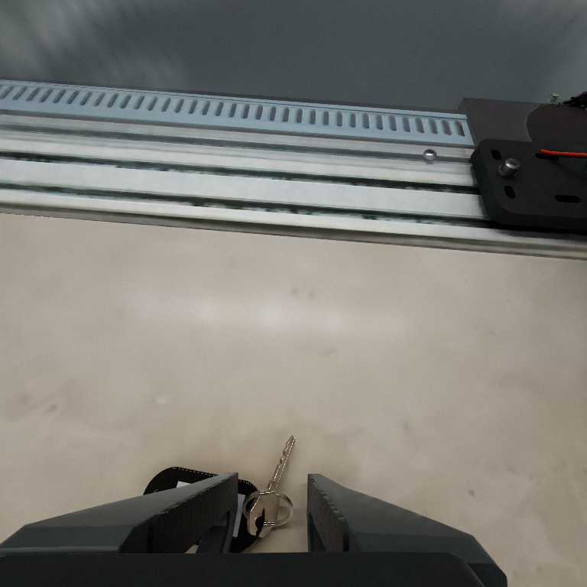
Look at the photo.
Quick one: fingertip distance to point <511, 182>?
8.8 in
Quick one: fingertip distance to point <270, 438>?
0.8 in
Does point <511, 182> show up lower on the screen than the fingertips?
no
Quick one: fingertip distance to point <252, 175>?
7.6 in
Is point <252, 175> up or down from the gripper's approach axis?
up
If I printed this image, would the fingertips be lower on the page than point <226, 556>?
no
